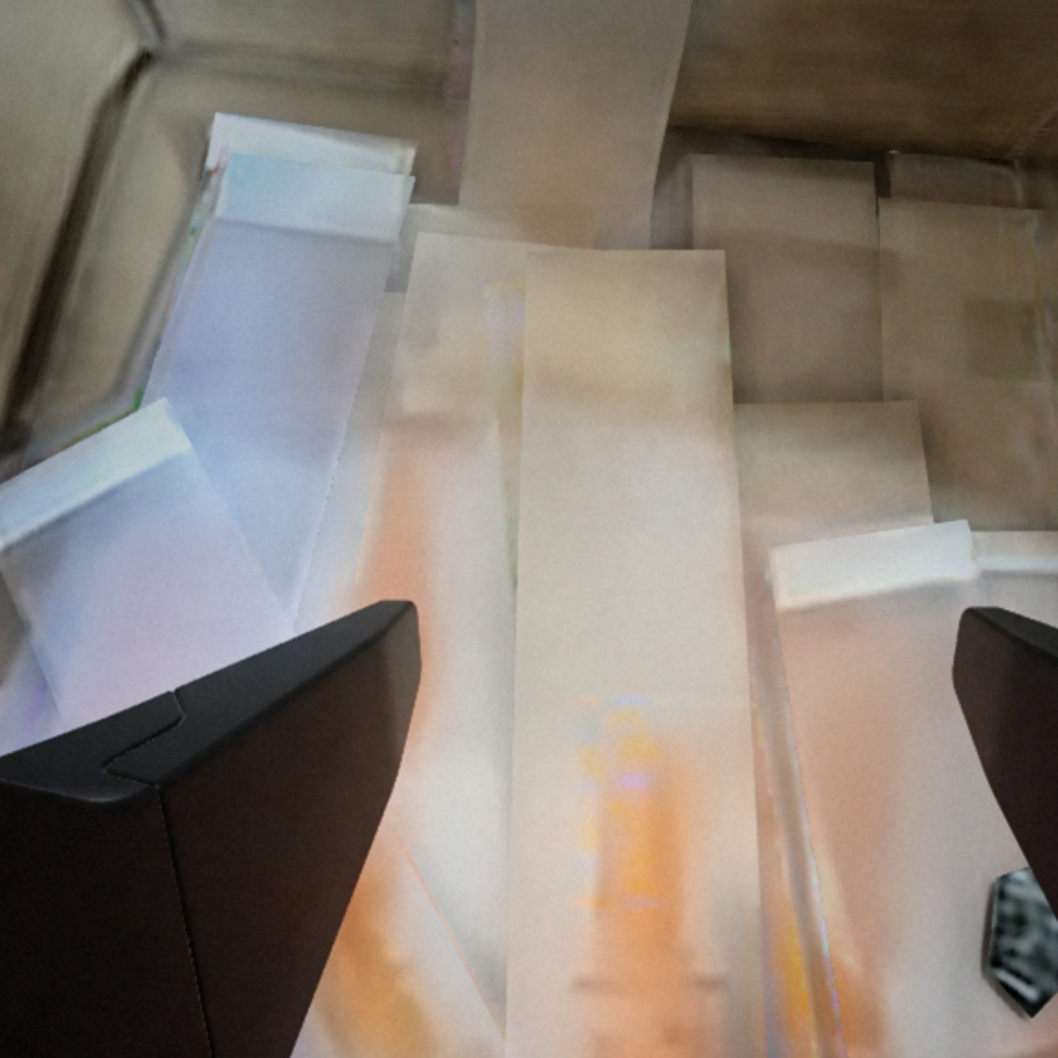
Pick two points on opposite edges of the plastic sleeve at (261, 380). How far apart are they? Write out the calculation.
Actual size ~ 4.6 cm
Edge pixels: (158, 353), (352, 405)
Apparent size = sqrt((352 - 158)**2 + (405 - 353)**2) = 201 px
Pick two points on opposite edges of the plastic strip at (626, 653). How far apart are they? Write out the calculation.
Actual size ~ 4.6 cm
Edge pixels: (516, 653), (747, 653)
Apparent size = 747 - 516 = 231 px
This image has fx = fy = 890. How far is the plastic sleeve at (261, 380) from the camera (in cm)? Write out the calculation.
Distance = focal length * actual size / apparent size = 890 * 4.6 / 201 = 20.4 cm
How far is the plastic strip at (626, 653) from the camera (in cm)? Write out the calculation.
Distance = focal length * actual size / apparent size = 890 * 4.6 / 231 = 17.7 cm
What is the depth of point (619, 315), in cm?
19.9
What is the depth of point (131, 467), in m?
0.188
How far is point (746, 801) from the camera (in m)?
0.169
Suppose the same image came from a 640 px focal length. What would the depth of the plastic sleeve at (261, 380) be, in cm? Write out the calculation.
Distance = focal length * actual size / apparent size = 640 * 4.6 / 201 = 14.6 cm
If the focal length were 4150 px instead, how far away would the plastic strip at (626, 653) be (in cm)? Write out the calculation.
Distance = focal length * actual size / apparent size = 4150 * 4.6 / 231 = 82.6 cm
